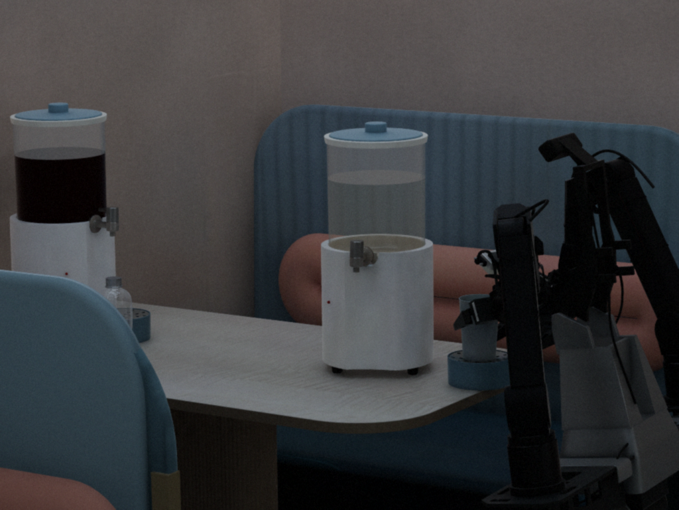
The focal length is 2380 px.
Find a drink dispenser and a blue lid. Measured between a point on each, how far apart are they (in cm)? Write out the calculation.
Drink dispenser: pixel (376, 293), depth ≈ 434.5 cm
Blue lid: pixel (53, 115), depth ≈ 468.5 cm
Gap in the image plane ≈ 71.8 cm
Depth gap = 468.5 − 434.5 = 34.0 cm
Distance = √(gap in the image plane² + depth gap²) = √(71.8² + 34.0²) = 79.4 cm
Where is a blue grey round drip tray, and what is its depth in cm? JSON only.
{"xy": [458, 372], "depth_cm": 428.1}
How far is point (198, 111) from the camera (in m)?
5.44
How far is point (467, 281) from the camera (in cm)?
535.2
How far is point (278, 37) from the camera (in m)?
5.69
